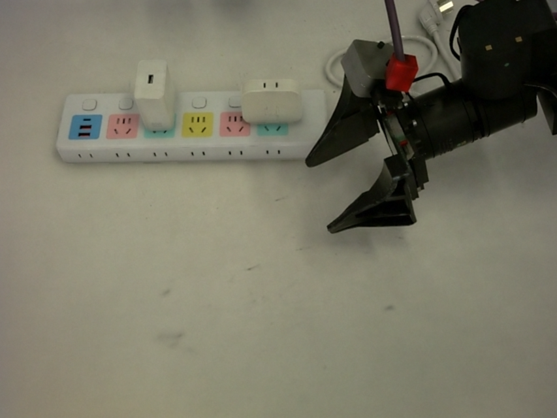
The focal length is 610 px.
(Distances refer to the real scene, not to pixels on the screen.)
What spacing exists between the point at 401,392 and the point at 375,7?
50.2 centimetres

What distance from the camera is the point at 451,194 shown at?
0.67 meters

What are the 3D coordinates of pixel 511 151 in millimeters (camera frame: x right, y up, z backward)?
(266, 65, -690)

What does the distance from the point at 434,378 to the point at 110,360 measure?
0.31m

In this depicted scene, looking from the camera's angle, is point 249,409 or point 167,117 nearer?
point 249,409

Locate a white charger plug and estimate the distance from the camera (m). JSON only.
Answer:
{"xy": [152, 82], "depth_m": 0.646}

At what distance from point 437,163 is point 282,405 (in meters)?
0.32

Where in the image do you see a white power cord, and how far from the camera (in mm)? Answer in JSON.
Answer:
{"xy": [426, 14], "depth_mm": 769}

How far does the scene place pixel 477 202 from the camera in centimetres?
65.9

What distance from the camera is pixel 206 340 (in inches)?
23.42

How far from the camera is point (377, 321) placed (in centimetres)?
59.8

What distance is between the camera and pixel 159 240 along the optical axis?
649 millimetres

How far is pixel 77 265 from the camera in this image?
638mm

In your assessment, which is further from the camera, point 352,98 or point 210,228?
point 210,228

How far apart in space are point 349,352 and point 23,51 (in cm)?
55.9

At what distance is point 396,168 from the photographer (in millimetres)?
482

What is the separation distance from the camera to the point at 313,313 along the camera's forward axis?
604mm

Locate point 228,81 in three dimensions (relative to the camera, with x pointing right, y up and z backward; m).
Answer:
(-0.062, 0.157, -0.752)

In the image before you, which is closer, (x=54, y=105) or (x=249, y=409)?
(x=249, y=409)

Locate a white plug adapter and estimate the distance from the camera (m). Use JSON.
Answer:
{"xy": [270, 108], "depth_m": 0.656}
